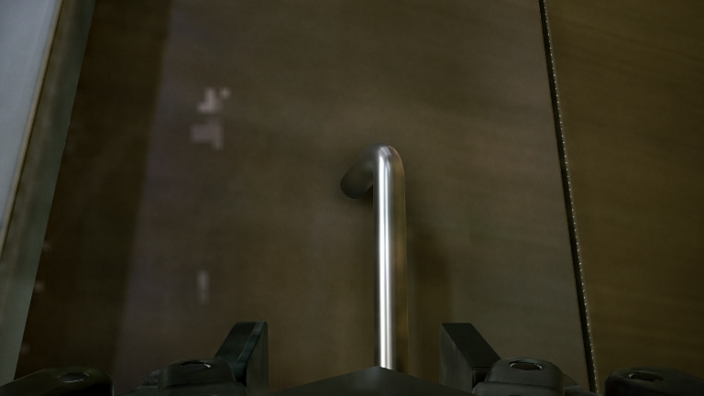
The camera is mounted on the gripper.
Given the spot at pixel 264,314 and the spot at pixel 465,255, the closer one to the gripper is the spot at pixel 264,314.
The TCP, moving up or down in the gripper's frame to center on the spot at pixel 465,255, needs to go 1.8 centimeters up.
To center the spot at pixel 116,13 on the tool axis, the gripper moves 6.7 centimeters left and 8.8 centimeters up.
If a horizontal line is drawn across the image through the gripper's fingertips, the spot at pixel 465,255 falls above it.
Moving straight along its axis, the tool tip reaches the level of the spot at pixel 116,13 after 5.1 centimeters.
